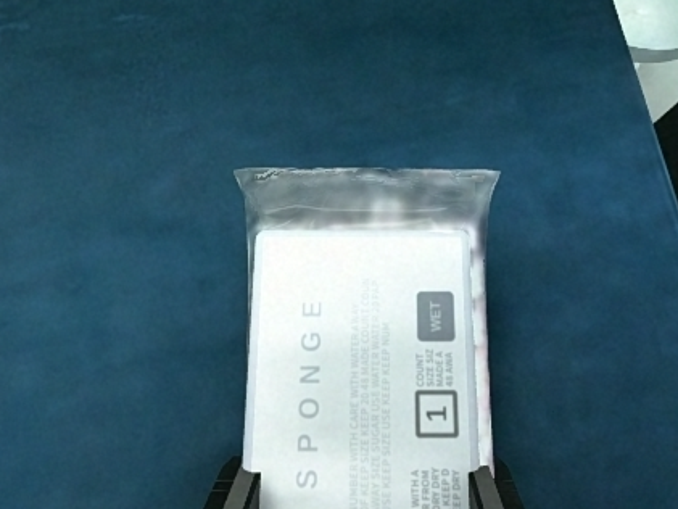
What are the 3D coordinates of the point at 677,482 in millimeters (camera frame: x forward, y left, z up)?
(163, -119, -80)

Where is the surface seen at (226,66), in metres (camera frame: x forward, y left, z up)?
(0.212, 0.047, 0.079)

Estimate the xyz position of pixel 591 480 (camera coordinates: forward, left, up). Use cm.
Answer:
(16.5, -8.9, -8.0)

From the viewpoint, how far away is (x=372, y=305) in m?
0.149

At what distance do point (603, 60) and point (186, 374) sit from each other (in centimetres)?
21.1

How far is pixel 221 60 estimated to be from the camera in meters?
0.213

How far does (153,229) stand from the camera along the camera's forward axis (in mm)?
197

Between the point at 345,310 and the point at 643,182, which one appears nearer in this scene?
the point at 345,310

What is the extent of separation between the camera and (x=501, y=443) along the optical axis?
170 millimetres

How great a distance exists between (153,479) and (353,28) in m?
0.193

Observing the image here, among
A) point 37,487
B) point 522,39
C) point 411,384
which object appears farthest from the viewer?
point 522,39

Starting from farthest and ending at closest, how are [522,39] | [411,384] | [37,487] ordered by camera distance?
[522,39], [37,487], [411,384]

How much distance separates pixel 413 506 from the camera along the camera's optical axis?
0.134 meters

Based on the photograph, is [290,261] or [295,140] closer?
[290,261]

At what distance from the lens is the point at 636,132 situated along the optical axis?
19.3 centimetres

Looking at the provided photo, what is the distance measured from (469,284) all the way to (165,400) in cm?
11.7

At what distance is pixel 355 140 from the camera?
0.200m

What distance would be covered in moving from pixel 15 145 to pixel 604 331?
24.3 centimetres

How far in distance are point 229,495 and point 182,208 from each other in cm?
11.1

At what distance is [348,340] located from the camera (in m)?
0.147

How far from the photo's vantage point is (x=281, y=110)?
20.6 centimetres

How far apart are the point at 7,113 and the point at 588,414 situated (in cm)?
25.7

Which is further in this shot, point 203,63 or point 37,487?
point 203,63
